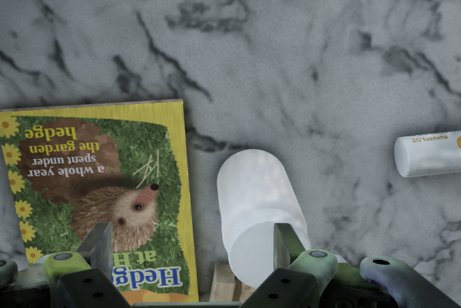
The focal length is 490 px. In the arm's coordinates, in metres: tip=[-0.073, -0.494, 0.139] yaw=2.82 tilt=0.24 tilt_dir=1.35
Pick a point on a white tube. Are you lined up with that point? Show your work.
White tube: at (437, 158)
Going straight down, the gripper lands at: (193, 118)
Gap right in the picture ≈ 0.164 m
Gap up in the picture ≈ -0.019 m
Picture right, in the arm's axes = (cos(yaw), sin(yaw)) = (cos(2.82), sin(2.82)) = (-0.949, 0.316)
Picture up, in the arm's axes = (-sin(yaw), cos(yaw)) = (-0.316, -0.949)
Move = gap right · picture right + gap up · picture up = 0.164 · (-0.949, 0.316) + (-0.019) · (-0.316, -0.949) = (-0.150, 0.070) m
New position = tip + move = (-0.073, -0.494) + (-0.150, 0.070) = (-0.223, -0.424) m
Length of the move = √((-0.150)² + 0.070²) = 0.166 m
Lined up (within 0.02 m)? 0.166 ≥ 0.02, so no
